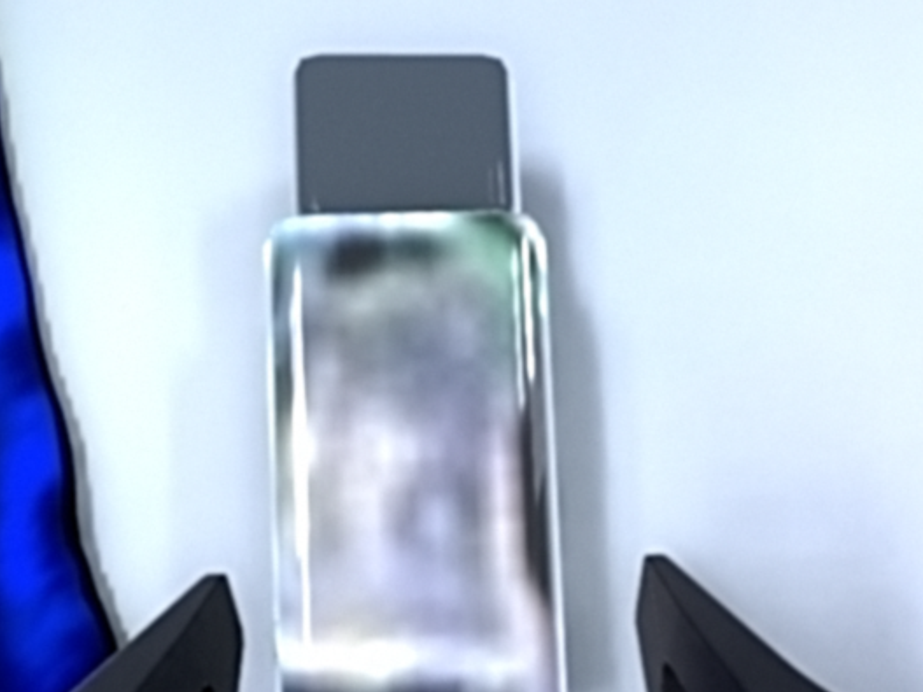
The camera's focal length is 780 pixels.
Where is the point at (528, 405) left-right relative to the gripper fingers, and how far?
Right 1.2 cm.

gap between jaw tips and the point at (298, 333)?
About 4.2 cm.

